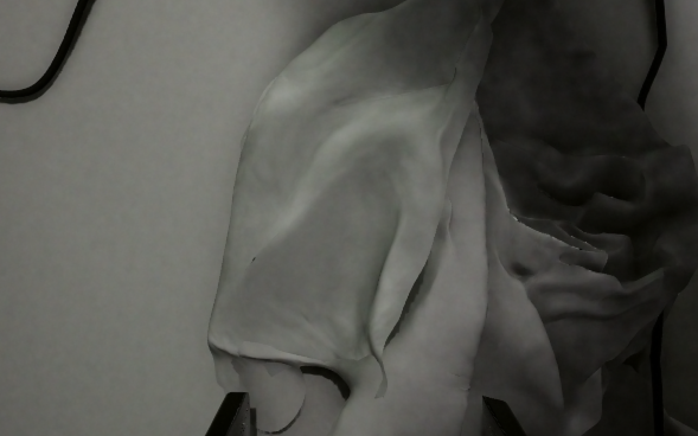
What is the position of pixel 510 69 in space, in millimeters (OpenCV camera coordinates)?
(70, -65, 203)

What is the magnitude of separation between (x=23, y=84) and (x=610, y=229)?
274 millimetres

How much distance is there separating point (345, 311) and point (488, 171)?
0.221 feet

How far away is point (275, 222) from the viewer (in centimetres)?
17.1

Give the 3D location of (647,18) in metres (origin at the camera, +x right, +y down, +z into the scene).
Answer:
(0.141, -0.095, 0.222)

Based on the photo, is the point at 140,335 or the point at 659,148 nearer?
the point at 659,148

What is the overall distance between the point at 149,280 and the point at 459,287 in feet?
0.56

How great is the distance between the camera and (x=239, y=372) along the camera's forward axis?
185 mm

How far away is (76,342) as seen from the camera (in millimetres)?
245

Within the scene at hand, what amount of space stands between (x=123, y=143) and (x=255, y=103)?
6.8 cm

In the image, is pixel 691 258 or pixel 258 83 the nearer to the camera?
pixel 691 258

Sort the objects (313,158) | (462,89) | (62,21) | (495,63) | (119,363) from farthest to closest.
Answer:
(119,363)
(62,21)
(495,63)
(313,158)
(462,89)

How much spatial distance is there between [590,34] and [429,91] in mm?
119

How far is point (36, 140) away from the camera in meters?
0.23

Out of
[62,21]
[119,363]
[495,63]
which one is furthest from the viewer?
[119,363]

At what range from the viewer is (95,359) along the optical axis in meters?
0.25

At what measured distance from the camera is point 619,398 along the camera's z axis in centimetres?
21.3

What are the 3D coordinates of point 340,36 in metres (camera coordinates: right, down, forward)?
(-0.004, -0.077, 0.197)

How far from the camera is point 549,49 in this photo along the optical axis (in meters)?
0.20

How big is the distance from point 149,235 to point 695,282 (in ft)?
0.90

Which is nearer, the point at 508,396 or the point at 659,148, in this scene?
the point at 508,396

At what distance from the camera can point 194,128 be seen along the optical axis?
23.0cm

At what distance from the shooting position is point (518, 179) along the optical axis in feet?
0.65
